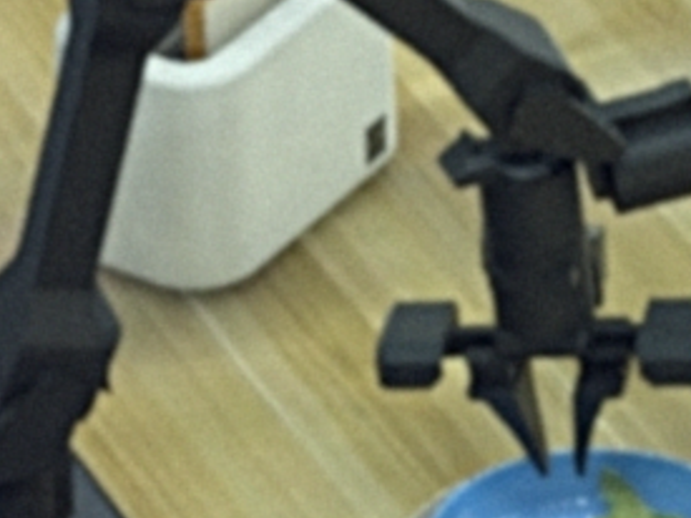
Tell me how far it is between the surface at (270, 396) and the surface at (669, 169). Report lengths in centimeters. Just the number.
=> 38
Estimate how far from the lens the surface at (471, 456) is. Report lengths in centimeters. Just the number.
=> 434
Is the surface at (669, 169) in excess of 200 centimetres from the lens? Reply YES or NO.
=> YES
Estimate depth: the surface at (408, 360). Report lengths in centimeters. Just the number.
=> 416
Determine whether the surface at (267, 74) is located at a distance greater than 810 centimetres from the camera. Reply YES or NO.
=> NO
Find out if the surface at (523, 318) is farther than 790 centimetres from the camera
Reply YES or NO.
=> NO
